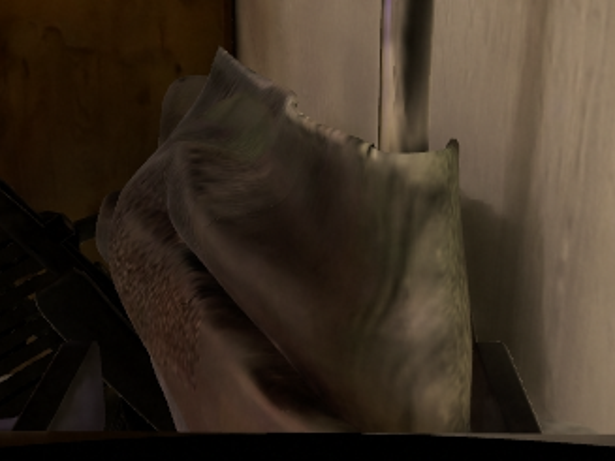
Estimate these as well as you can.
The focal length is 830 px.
lens-to-spot at pixel (369, 367) distance = 30.9 cm.
the spot at pixel (130, 42) distance from viewpoint = 135.2 cm.
the spot at pixel (279, 399) distance to camera = 33.6 cm.
the spot at pixel (501, 403)–the spot at pixel (93, 125) distance = 131.9 cm.
the spot at pixel (93, 125)/the spot at pixel (501, 403) farther from lens = The spot at pixel (93, 125).
